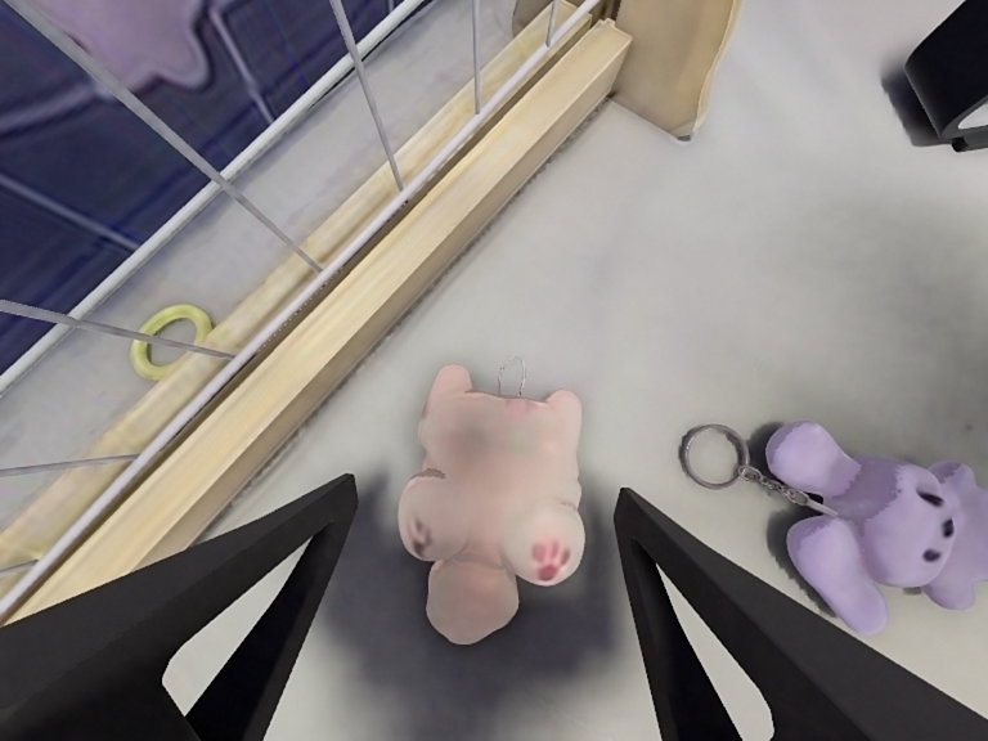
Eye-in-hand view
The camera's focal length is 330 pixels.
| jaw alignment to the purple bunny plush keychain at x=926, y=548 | right: 6.3 inches / down: 0.9 inches |
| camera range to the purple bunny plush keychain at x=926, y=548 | 4.7 inches |
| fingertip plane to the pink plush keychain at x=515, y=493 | 0.4 inches |
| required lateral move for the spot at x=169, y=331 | left |
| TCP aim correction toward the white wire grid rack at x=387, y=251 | left: 1.9 inches / up: 2.9 inches |
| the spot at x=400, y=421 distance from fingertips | 2.7 inches |
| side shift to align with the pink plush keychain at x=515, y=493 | right: 0.4 inches |
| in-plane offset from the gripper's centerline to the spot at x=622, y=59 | right: 2.5 inches / up: 6.5 inches |
